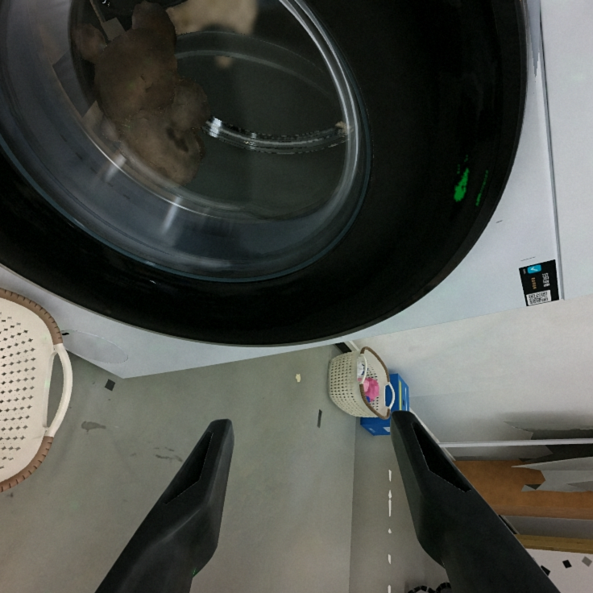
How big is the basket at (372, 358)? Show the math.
Real size ≈ 27.0 cm
Opposite edges: (349, 352), (368, 417)
Size in the image = √((368 − 349)² + (417 − 352)²) = 68 px
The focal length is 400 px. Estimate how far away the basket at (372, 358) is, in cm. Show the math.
Distance = focal length × real size ÷ size in the image = 400 × 27.0 ÷ 68 = 158.8 cm
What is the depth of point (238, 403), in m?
1.04
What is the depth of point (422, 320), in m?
0.45
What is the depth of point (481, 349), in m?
1.55
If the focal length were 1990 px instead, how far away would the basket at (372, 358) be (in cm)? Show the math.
Distance = focal length × real size ÷ size in the image = 1990 × 27.0 ÷ 68 = 790.1 cm
